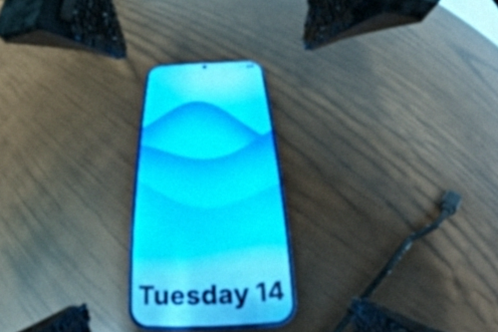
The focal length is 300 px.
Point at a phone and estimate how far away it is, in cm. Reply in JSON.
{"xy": [214, 278], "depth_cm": 12.9}
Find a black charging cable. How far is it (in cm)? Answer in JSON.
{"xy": [337, 331], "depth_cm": 11.0}
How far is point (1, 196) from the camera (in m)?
0.158
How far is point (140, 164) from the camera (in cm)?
15.4
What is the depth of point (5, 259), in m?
0.140
